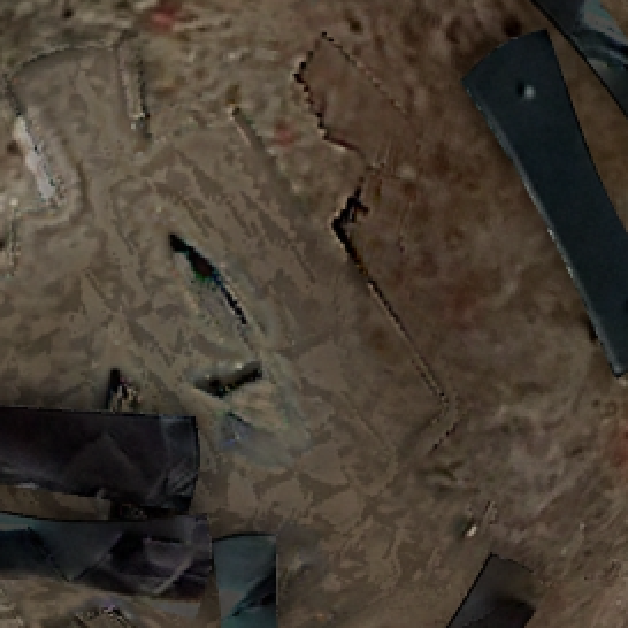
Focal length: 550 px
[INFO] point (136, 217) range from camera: 8cm.
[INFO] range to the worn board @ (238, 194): 8cm.
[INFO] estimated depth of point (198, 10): 8cm.
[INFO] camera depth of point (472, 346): 9cm.
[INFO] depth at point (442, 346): 9cm.
